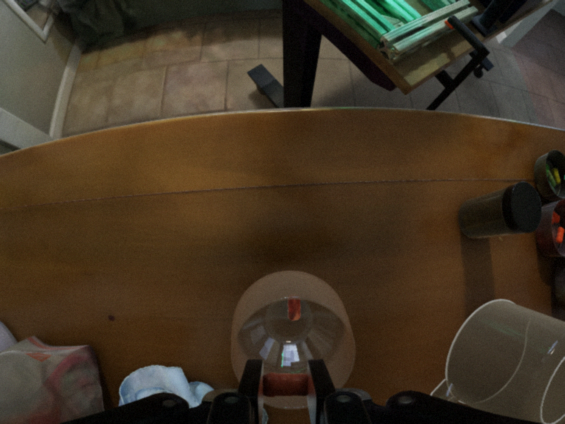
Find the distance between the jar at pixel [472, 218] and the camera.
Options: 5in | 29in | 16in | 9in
9in

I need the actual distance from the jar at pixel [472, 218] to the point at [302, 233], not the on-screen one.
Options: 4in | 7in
7in

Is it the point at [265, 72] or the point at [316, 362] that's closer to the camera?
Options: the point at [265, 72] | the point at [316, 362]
the point at [316, 362]

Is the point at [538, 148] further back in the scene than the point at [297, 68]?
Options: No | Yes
No

